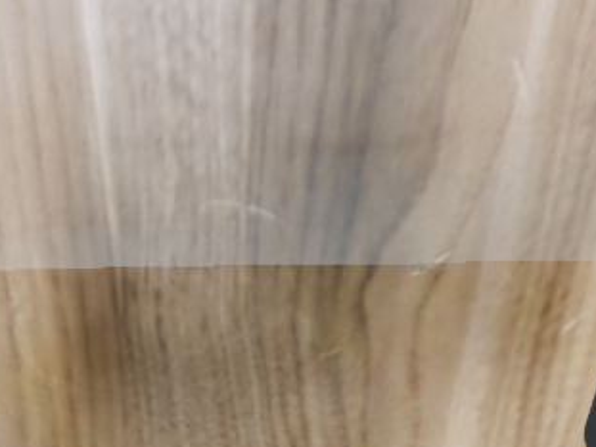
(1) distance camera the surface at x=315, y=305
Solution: About 11.3 inches.
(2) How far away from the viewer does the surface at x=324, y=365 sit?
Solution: Depth: 11.9 inches.
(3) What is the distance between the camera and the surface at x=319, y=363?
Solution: Roughly 11.9 inches.
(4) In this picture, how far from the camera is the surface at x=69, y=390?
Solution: About 11.9 inches from the camera.
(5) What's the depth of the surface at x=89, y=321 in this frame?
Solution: That's 11.2 inches.
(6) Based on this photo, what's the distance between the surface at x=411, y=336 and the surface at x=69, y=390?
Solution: They're about 4.3 inches apart.
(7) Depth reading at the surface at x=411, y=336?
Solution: It's about 11.7 inches away.
